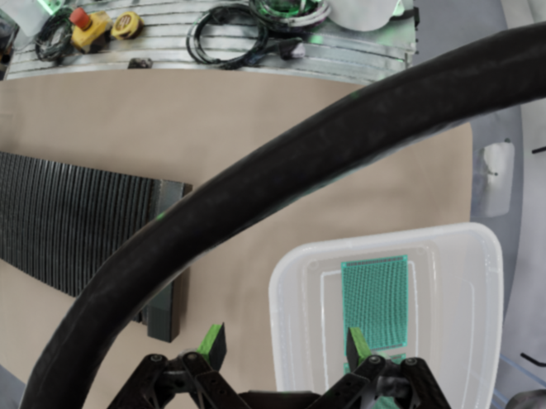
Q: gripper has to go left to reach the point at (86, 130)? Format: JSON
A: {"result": true}
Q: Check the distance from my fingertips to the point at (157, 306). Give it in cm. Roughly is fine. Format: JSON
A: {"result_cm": 16}
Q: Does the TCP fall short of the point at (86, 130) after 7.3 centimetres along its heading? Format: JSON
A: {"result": true}
